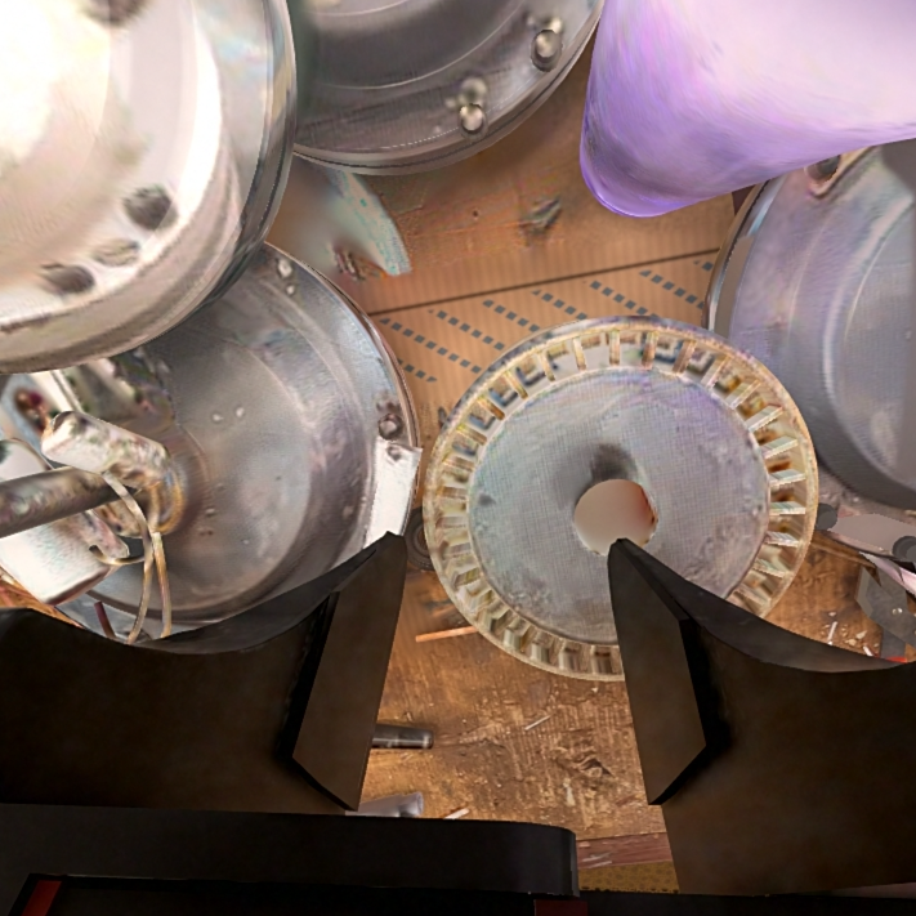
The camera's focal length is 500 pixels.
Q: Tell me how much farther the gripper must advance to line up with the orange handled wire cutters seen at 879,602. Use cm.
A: 3.9 cm
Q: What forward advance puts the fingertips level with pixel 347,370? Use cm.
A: 6.9 cm
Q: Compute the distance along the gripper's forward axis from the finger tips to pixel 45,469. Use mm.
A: 18 mm
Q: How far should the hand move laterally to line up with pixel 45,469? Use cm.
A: 14.5 cm to the left
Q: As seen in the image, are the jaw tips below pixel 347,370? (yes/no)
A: yes
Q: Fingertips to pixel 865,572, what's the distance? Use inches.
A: 8.1 in
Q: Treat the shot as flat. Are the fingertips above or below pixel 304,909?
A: above
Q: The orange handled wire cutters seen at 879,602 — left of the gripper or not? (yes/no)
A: no
